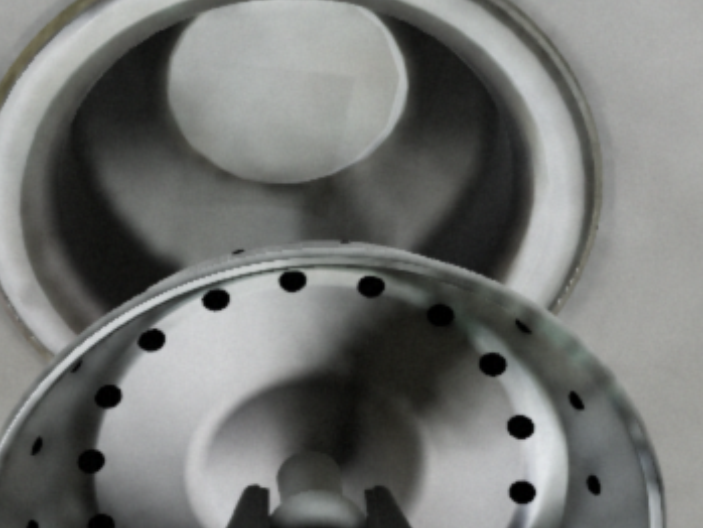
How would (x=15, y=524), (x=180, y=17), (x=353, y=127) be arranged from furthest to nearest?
1. (x=353, y=127)
2. (x=180, y=17)
3. (x=15, y=524)

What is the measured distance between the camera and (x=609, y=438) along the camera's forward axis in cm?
21.0

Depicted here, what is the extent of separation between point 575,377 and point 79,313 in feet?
0.524

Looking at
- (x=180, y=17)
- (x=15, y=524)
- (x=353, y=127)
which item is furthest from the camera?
(x=353, y=127)

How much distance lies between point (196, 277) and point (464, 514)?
57 millimetres

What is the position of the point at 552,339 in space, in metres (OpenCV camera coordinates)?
(0.022, 0.008, 0.197)

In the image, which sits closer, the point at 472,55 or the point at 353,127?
the point at 472,55

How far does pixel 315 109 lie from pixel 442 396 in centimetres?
16.2

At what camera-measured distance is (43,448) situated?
0.698ft

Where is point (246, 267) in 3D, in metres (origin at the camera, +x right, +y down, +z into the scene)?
(-0.011, 0.000, 0.189)

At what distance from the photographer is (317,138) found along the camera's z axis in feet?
1.240

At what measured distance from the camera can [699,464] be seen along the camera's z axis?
1.222 ft

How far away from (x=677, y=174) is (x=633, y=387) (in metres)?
0.050

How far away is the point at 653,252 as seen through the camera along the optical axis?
0.342m

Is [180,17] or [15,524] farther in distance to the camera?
[180,17]

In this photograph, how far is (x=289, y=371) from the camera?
217mm

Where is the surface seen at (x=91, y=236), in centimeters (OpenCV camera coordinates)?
(-5.1, -0.5, 35.8)

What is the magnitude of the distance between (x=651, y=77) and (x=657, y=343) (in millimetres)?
59

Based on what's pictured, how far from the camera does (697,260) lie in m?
0.343

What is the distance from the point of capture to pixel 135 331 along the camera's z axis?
0.211m

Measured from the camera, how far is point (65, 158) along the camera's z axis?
347 mm

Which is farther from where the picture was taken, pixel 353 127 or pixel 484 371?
pixel 353 127
